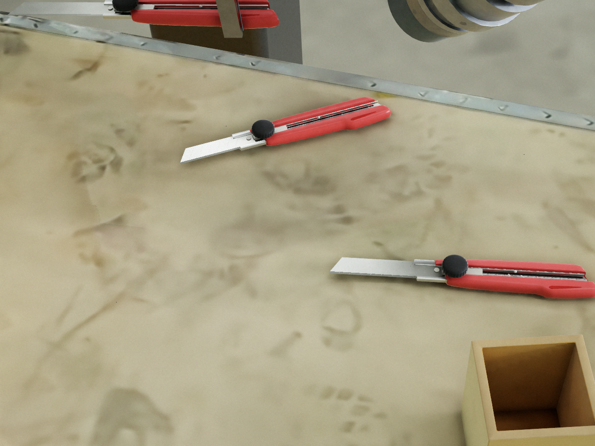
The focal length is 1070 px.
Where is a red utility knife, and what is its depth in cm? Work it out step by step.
Location: (526, 278)
Edges: (461, 287), (464, 257)
Size in pixels = sqrt((464 - 461)**2 + (287 - 257)**2) = 30 px
Actual size ~ 2.5 cm
Distance from the camera = focal length * actual size / size in pixels = 1070 * 2.5 / 30 = 89.2 cm
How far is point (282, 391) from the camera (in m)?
0.855
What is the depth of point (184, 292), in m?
0.922
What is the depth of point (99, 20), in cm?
230.6
